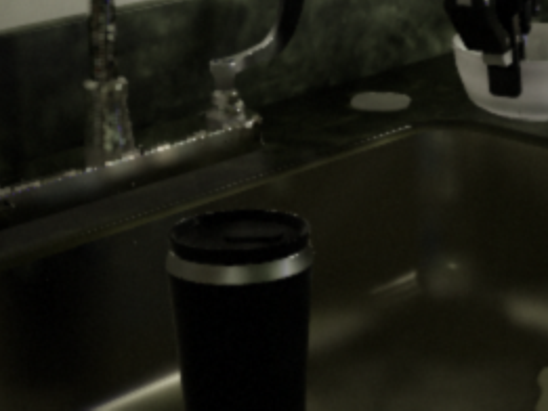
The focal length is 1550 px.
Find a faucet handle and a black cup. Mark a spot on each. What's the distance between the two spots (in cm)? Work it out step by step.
Faucet handle: pixel (282, 36), depth: about 116.2 cm
Black cup: pixel (238, 307), depth: about 87.7 cm
Offset in the image plane: about 15.3 cm
Depth offset = 116.2 - 87.7 = 28.5 cm
Distance = sqrt(offset in the image plane^2 + depth offset^2) = sqrt(15.3^2 + 28.5^2) = 32.3 cm
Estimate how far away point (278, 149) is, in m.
1.113
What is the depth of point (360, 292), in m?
1.152
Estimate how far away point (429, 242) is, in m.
1.202
